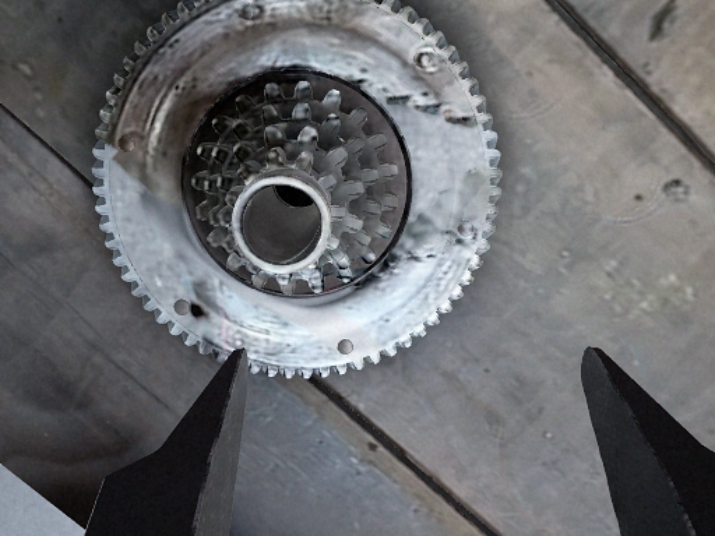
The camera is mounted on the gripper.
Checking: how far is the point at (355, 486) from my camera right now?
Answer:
10.4 inches
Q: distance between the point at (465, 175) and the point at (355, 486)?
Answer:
4.5 inches
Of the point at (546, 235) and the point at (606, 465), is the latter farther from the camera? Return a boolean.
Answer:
false
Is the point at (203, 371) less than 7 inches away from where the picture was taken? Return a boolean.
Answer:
false
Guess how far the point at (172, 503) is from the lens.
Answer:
3.5 inches
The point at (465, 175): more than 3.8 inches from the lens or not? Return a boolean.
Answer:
true
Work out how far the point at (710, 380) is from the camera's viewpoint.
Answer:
10.2 inches
